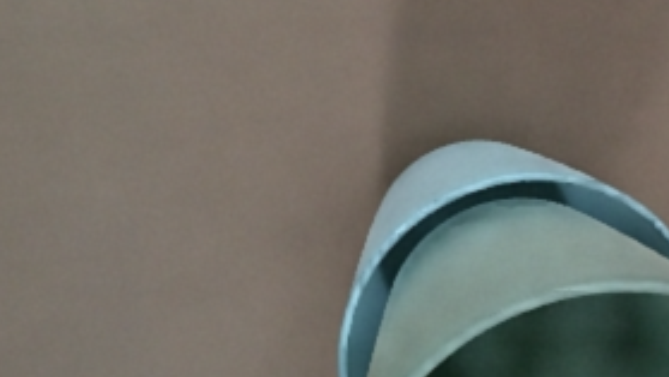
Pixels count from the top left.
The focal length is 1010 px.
Operator: Pixel (x=101, y=327) — depth? Answer in millimeters.
Robot: 291 millimetres
Operator: Does pixel (x=305, y=37) or pixel (x=420, y=262) sit farther from the camera?
Robot: pixel (x=305, y=37)
Operator: Give me the range from the camera to pixel (x=348, y=370). Answer in millimeters.
Robot: 207 millimetres
